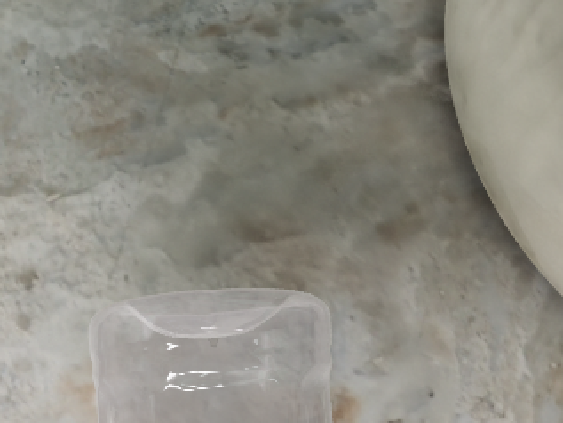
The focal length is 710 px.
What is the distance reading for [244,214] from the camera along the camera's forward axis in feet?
0.715

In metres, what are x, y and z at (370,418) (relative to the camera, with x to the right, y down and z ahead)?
(0.027, 0.062, 0.206)

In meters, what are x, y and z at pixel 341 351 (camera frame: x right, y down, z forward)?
(0.018, 0.042, 0.210)

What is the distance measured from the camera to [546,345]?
0.705 ft

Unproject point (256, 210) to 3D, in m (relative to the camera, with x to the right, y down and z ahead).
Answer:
(-0.008, 0.000, 0.218)

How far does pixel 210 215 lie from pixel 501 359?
0.102 metres

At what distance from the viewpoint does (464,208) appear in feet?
0.732

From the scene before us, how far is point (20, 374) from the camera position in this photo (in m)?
0.202

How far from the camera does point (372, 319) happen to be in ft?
0.699

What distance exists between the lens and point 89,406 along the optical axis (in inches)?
7.94

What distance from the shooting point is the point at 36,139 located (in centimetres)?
21.9

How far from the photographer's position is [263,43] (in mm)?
231

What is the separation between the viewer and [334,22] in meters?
0.235
